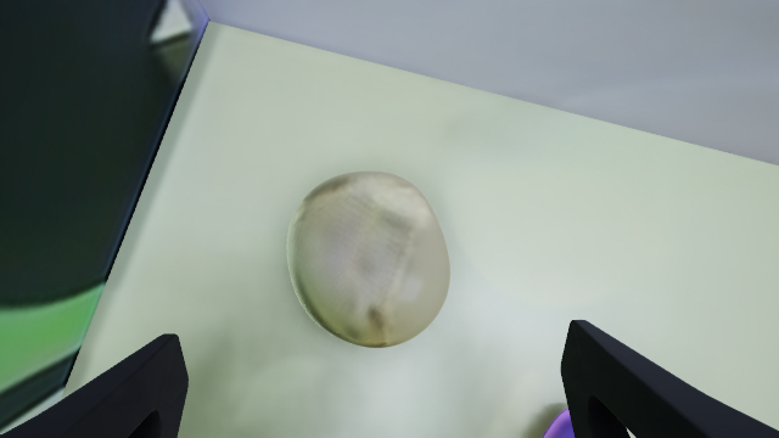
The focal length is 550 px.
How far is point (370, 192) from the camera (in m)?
0.164
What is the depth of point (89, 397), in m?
0.082
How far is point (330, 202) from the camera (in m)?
0.165
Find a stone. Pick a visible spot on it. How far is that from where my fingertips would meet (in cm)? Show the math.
Where the fingertips would meet: pixel (374, 349), depth ≈ 11.3 cm
Stone: pixel (352, 258), depth ≈ 15.7 cm
Ahead = object depth - fingertip depth = 15.7 - 11.3 = 4.4 cm
Right of the fingertips ≈ -0.8 cm
Down from the fingertips ≈ -1.6 cm
Straight-line distance = √(ahead² + right² + down²) = √(4.4² + (-0.8)² + (-1.6)²) = 4.7 cm
